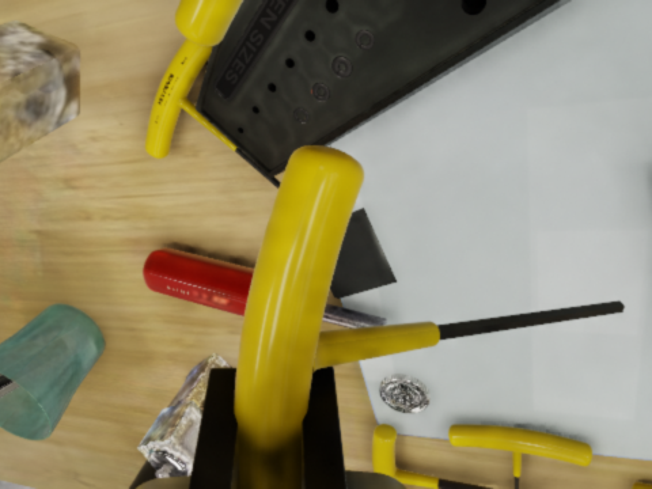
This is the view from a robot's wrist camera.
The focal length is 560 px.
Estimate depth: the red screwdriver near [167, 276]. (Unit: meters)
That's 0.340 m.
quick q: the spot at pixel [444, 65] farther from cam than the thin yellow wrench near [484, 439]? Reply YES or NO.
NO
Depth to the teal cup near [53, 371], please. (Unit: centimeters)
Approximately 38.4 cm.
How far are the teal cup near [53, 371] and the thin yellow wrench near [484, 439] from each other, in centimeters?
About 29.2 cm apart.
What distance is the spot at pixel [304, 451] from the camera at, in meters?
About 0.103 m from the camera.
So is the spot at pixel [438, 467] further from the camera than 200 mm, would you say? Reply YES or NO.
YES
